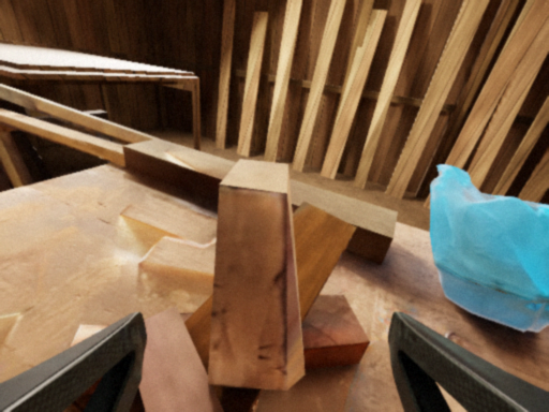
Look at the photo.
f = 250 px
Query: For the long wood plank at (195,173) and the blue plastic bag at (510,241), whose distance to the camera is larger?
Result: long wood plank
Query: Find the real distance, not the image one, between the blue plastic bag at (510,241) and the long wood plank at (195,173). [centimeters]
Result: 55.8
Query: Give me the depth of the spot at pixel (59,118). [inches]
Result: 34.0
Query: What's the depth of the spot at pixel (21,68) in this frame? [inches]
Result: 46.6
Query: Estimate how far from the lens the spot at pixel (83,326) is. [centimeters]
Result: 25.2
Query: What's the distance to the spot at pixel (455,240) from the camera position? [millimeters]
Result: 371
